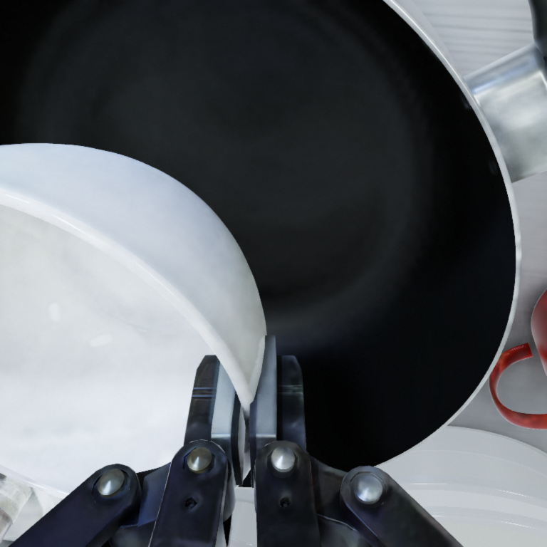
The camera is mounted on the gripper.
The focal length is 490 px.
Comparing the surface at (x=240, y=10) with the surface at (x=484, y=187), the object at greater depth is the surface at (x=240, y=10).
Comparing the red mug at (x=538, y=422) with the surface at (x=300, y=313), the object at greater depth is the surface at (x=300, y=313).
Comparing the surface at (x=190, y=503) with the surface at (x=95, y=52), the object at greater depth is the surface at (x=95, y=52).
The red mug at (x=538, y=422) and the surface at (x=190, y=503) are 8.1 inches apart.
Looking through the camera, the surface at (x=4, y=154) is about 4.5 inches away.
